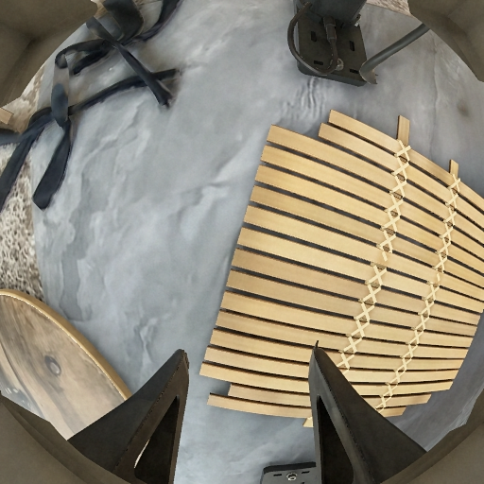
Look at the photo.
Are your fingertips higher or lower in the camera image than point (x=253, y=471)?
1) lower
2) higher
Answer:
2) higher
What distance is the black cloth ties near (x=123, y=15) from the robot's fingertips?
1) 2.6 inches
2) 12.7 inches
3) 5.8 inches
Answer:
2) 12.7 inches
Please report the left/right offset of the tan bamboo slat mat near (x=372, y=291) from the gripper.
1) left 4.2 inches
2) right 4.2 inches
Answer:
2) right 4.2 inches
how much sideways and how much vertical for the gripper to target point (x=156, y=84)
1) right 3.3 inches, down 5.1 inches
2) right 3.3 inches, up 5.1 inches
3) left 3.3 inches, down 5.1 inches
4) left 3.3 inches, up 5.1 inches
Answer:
4) left 3.3 inches, up 5.1 inches
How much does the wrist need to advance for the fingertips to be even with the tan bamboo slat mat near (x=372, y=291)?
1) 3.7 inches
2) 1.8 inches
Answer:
1) 3.7 inches
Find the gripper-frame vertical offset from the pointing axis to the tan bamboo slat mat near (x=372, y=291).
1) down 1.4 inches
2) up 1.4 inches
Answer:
1) down 1.4 inches
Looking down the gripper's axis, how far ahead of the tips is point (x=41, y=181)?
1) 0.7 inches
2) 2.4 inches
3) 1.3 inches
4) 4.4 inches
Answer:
4) 4.4 inches
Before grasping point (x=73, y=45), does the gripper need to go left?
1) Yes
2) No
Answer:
1) Yes
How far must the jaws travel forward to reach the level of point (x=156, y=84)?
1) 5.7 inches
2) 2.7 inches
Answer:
1) 5.7 inches
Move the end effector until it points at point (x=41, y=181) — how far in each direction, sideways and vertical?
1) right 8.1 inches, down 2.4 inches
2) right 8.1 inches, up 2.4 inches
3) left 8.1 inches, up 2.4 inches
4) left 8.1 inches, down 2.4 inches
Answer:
3) left 8.1 inches, up 2.4 inches
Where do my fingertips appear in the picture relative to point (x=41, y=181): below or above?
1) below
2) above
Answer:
1) below
